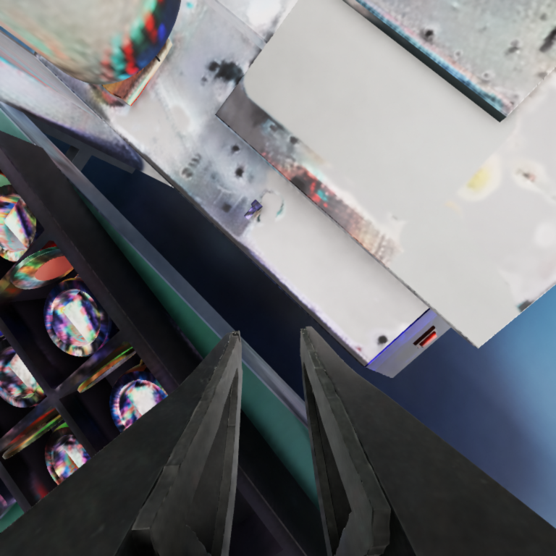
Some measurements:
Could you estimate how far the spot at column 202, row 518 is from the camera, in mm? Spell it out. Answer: Sixty-three millimetres.
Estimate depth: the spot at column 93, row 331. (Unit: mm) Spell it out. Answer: One hundred forty-five millimetres.
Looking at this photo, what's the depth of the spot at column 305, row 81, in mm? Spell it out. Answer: One hundred fifty millimetres.
